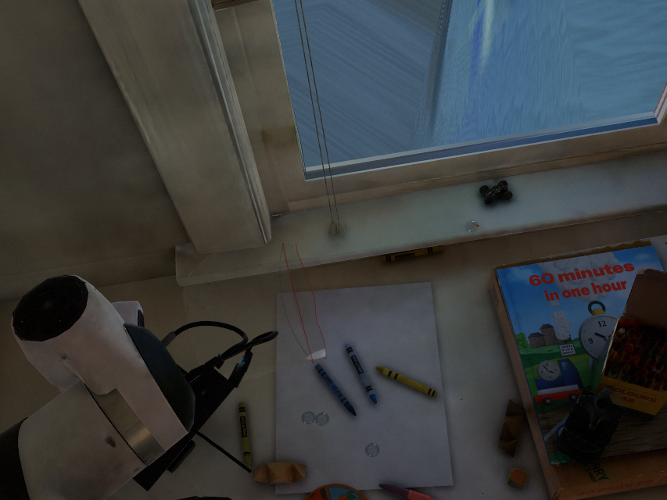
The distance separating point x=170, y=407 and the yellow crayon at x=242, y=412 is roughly 37.1 centimeters.
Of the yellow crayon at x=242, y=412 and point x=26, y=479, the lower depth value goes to point x=26, y=479.
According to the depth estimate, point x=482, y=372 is 101.3 centimeters from the camera.
